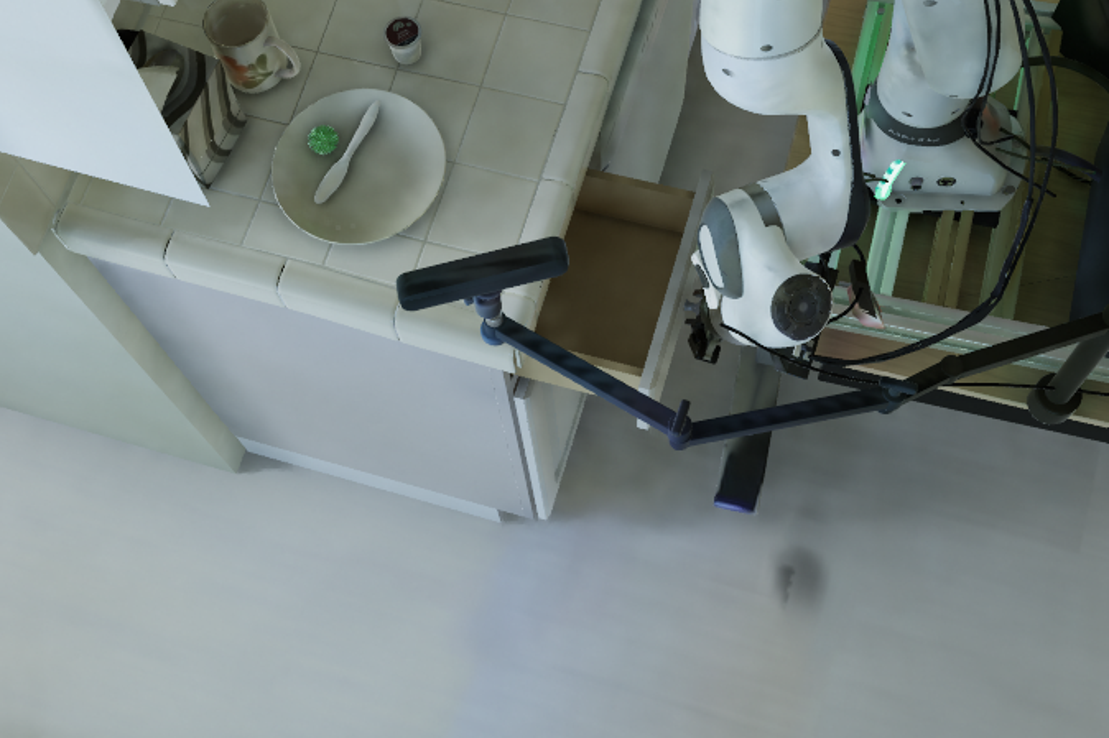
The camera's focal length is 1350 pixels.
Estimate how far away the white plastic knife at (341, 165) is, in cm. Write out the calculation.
Physical span: about 14.7 cm
Edges: (317, 203), (380, 106)
Apparent span = sqrt((380 - 317)^2 + (203 - 106)^2) = 116 px
Distance = focal length * physical span / apparent span = 1350 * 14.7 / 116 = 171.1 cm
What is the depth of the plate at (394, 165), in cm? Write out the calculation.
Physical span: about 21.6 cm
Edges: (271, 166), (445, 166)
Apparent span = 445 - 271 = 174 px
Distance = focal length * physical span / apparent span = 1350 * 21.6 / 174 = 167.6 cm
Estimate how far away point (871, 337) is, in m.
1.709
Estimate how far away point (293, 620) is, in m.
2.478
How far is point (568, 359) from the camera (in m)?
1.404
